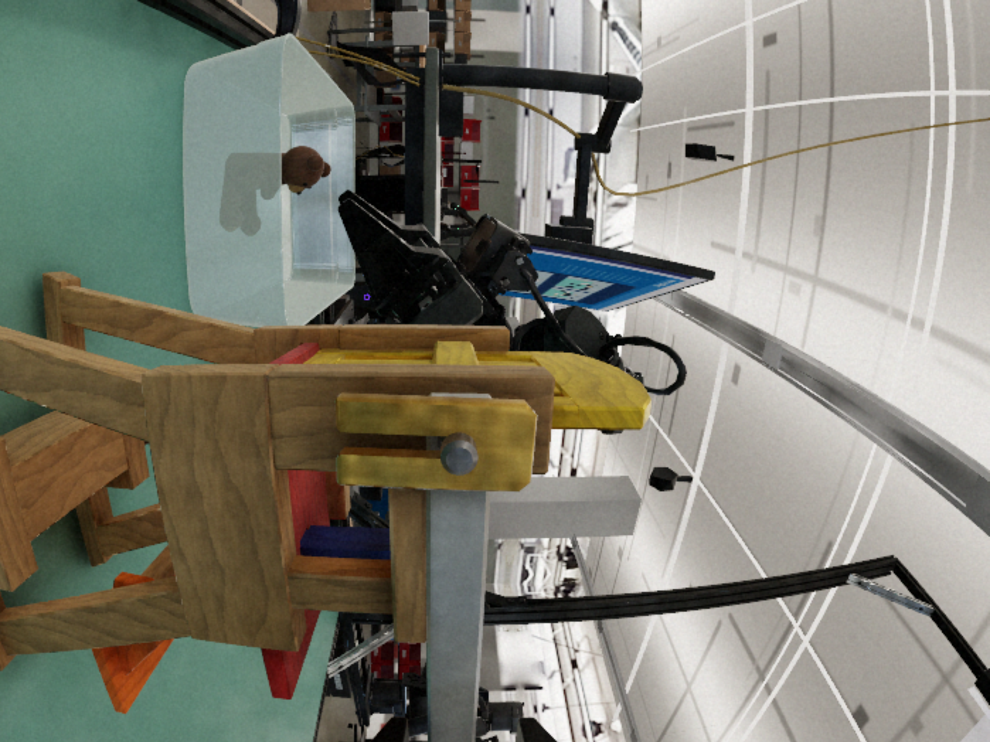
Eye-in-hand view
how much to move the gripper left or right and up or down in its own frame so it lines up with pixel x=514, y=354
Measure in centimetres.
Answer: right 1.8 centimeters; up 8.0 centimeters
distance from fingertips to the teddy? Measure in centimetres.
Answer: about 34.0 centimeters
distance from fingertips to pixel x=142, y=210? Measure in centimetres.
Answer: about 27.2 centimeters
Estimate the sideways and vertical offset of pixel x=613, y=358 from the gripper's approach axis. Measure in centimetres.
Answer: right 12.2 centimeters; up 4.3 centimeters
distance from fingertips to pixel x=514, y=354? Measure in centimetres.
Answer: about 10.9 centimeters
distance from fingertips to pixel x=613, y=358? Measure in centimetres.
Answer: about 31.7 centimeters
